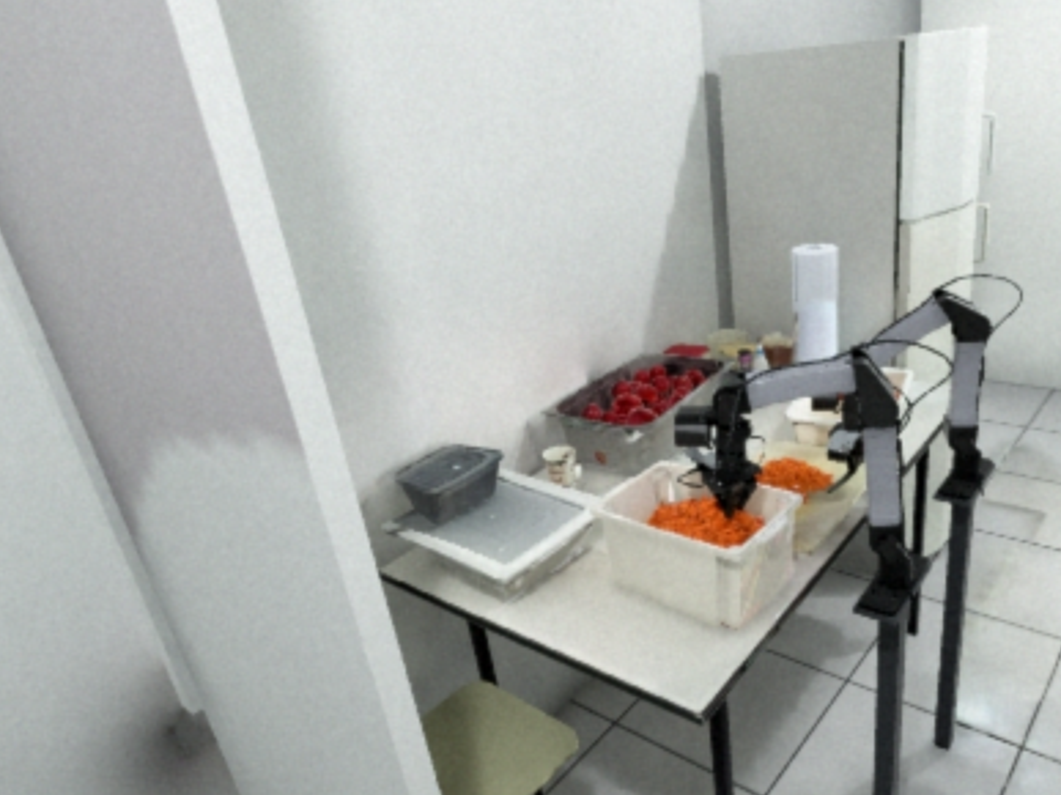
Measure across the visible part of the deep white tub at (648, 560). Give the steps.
Actual size ≈ 37.4 cm
Opposite edges: (603, 522), (792, 568)
Size in the image = √((792 - 603)² + (568 - 522)²) = 195 px
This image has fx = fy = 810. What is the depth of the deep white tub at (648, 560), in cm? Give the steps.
Depth = focal length × actual size / size in the image = 810 × 37.4 / 195 = 155.4 cm
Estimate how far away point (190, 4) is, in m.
0.63
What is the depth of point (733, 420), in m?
1.33
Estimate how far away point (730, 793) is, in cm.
160.4
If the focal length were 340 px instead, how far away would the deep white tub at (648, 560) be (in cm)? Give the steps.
Depth = focal length × actual size / size in the image = 340 × 37.4 / 195 = 65.2 cm
